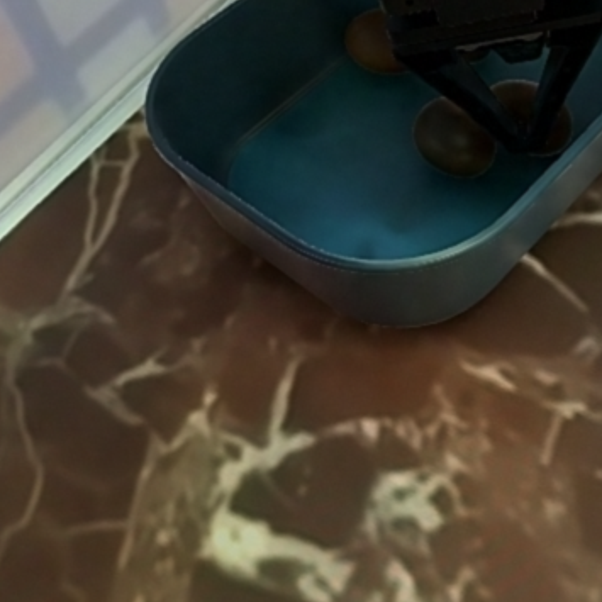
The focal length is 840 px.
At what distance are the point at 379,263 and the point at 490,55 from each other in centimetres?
17.0

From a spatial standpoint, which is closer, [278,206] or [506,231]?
[506,231]

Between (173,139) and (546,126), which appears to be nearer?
(546,126)

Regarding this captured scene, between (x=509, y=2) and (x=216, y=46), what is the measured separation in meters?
0.154

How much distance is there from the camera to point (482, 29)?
0.244m

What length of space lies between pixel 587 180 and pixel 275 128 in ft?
0.465

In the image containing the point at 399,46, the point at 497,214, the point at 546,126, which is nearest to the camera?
the point at 399,46

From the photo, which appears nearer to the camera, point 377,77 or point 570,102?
point 570,102

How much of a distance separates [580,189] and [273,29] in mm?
152

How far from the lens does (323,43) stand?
1.273ft

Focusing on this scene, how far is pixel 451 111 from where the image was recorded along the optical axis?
0.330 metres

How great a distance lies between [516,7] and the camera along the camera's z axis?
9.17 inches

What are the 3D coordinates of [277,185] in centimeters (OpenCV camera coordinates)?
(-1.0, -5.0, 35.9)

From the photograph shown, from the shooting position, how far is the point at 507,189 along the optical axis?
1.097ft

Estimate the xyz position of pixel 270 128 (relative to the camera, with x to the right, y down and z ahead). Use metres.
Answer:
(-0.014, -0.079, 0.379)

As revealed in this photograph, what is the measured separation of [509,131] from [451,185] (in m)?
0.046

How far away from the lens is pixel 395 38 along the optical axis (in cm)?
25.3

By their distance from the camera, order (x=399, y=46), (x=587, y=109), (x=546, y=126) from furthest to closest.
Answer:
(x=587, y=109) > (x=546, y=126) > (x=399, y=46)

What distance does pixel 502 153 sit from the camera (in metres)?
0.345

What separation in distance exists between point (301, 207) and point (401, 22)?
0.112 m

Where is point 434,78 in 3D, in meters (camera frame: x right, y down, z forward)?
(0.045, -0.076, 0.277)

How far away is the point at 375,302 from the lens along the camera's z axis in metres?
0.288

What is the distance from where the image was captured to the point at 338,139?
1.205 feet
